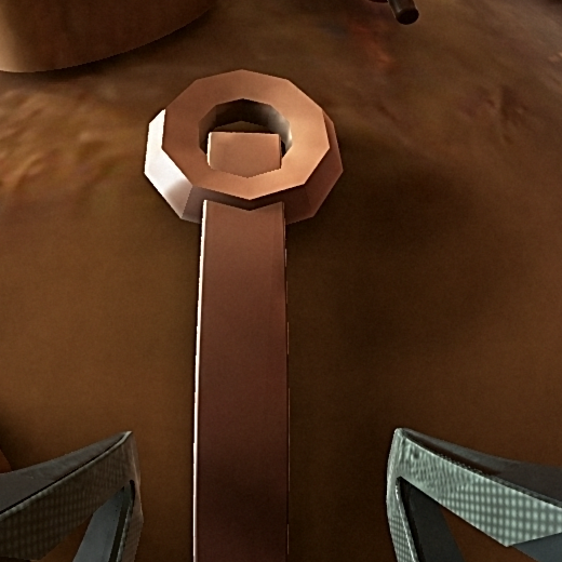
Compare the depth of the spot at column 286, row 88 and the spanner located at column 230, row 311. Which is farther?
spot at column 286, row 88
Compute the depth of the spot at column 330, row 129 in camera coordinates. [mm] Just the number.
134
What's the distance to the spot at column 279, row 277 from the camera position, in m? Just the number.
0.11
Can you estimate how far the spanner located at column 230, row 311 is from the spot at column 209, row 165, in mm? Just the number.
49
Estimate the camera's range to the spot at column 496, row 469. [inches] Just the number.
2
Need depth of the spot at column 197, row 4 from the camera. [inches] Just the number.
7
